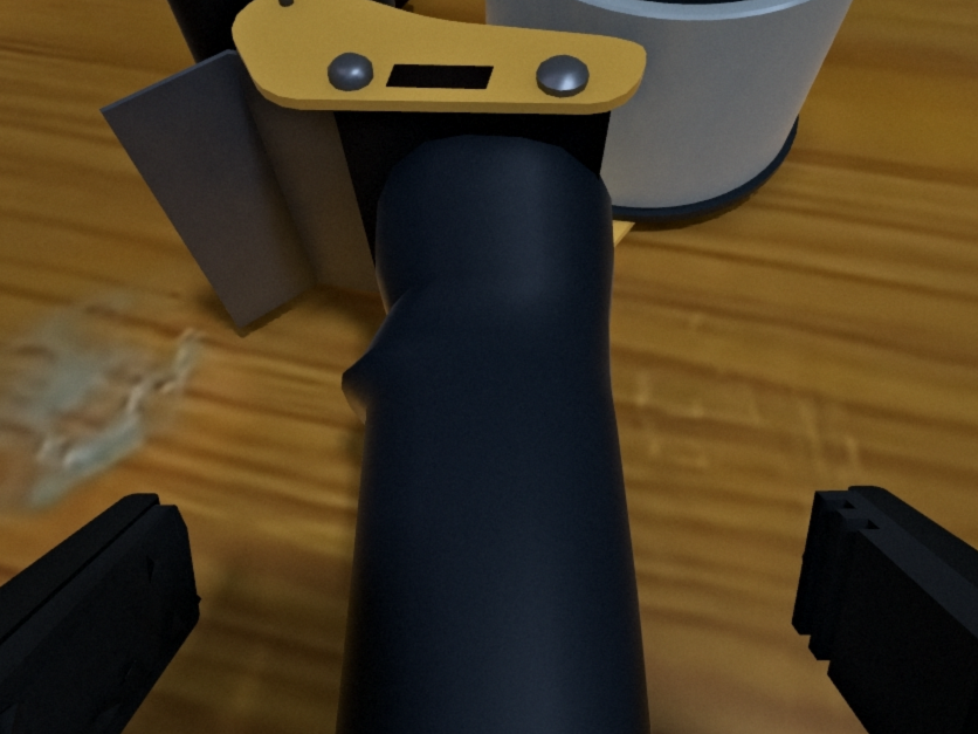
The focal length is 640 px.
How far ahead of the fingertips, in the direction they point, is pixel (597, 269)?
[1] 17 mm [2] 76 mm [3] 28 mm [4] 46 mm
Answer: [4] 46 mm
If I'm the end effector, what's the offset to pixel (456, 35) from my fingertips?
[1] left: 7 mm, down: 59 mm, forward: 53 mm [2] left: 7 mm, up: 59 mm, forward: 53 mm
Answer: [2] left: 7 mm, up: 59 mm, forward: 53 mm
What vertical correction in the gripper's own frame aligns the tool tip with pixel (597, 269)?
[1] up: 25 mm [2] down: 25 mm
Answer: [1] up: 25 mm
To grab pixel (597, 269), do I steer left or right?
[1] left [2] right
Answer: [2] right
